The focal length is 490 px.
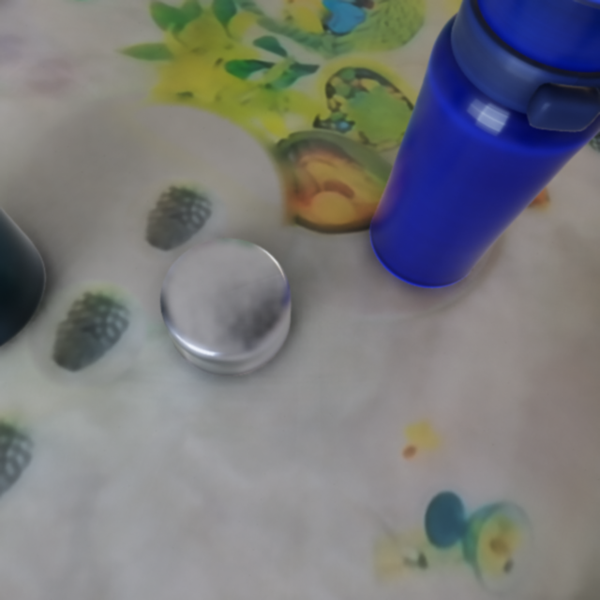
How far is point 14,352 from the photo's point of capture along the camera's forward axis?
0.269 meters

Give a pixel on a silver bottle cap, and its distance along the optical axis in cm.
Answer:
(222, 285), 25.5 cm

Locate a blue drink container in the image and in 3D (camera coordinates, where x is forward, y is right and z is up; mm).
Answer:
(517, 129), at (176, 78, 61)

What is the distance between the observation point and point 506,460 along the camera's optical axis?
26.4 cm

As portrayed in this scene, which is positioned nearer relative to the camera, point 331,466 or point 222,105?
point 331,466

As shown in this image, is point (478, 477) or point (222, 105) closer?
point (478, 477)

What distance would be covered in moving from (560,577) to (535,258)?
0.181m

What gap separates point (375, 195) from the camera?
0.325 meters

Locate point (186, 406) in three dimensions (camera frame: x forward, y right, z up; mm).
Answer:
(264, -61, -57)

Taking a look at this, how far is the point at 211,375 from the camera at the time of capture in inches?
10.68

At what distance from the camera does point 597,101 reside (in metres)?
0.158

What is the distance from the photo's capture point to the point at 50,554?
0.233 m

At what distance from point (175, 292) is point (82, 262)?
0.079m

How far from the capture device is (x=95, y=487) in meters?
0.245

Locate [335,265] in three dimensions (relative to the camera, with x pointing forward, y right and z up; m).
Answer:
(0.303, 0.022, 0.021)

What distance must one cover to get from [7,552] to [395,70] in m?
0.386

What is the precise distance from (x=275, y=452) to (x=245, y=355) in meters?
0.055

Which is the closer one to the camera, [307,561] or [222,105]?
[307,561]

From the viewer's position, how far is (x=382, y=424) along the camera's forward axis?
0.267 m
